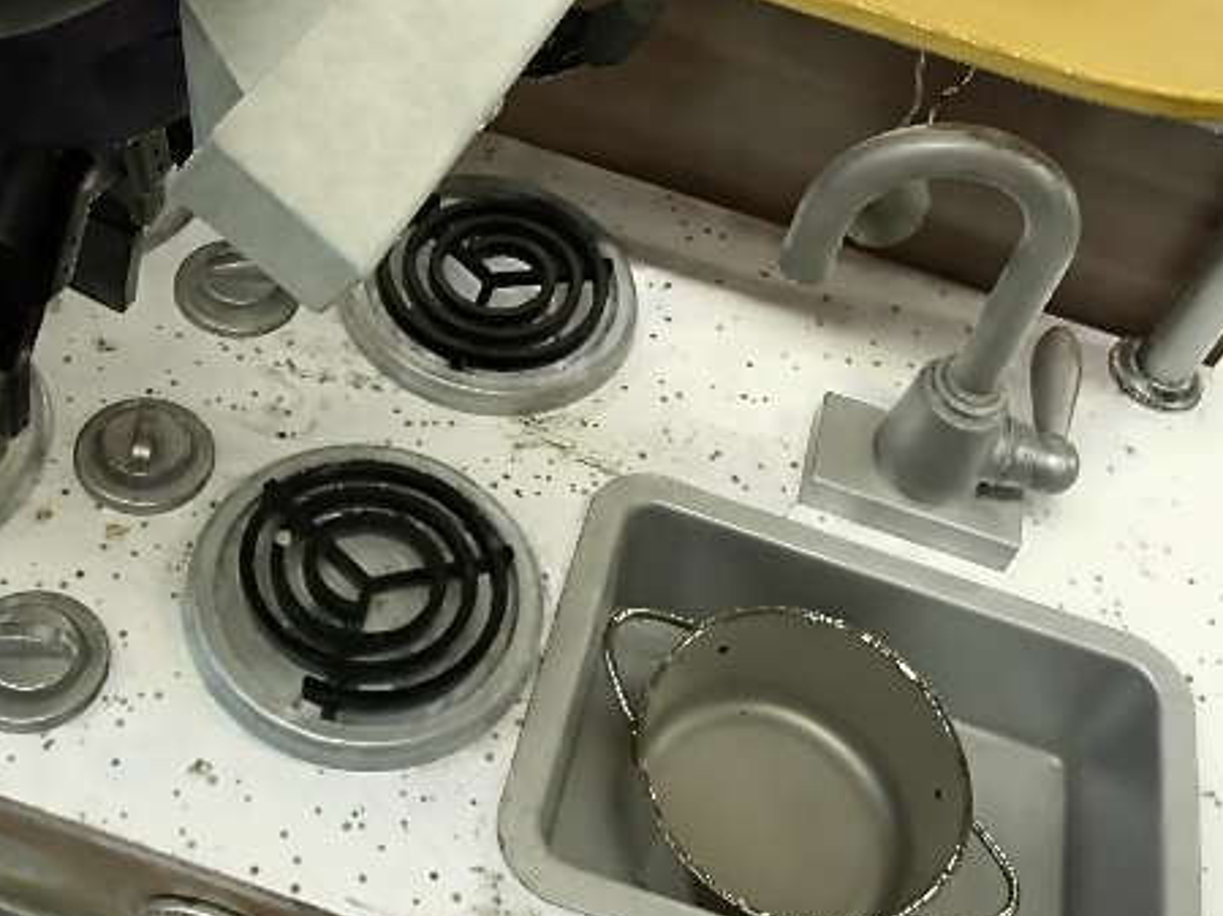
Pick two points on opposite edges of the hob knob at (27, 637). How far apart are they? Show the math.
Real span ≈ 3.4 cm
Edge pixels: (27, 604), (27, 697)
Span in the image = 697 - 604 = 93 px
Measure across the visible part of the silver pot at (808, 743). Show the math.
Real span ≈ 13.2 cm
Edge pixels: (623, 796), (964, 755)
Span in the image = sqrt((964 - 623)^2 + (796 - 755)^2) = 343 px
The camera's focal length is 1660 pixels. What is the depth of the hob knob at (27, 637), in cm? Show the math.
Distance = focal length * real span / span in the image = 1660 * 3.4 / 93 = 60.7 cm
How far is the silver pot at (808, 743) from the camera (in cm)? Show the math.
Distance = focal length * real span / span in the image = 1660 * 13.2 / 343 = 63.9 cm
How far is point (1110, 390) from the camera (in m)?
0.778
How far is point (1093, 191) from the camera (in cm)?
74.9
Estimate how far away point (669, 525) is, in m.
0.688
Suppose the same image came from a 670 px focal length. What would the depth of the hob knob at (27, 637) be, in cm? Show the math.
Distance = focal length * real span / span in the image = 670 * 3.4 / 93 = 24.5 cm
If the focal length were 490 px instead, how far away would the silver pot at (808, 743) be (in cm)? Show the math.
Distance = focal length * real span / span in the image = 490 * 13.2 / 343 = 18.9 cm
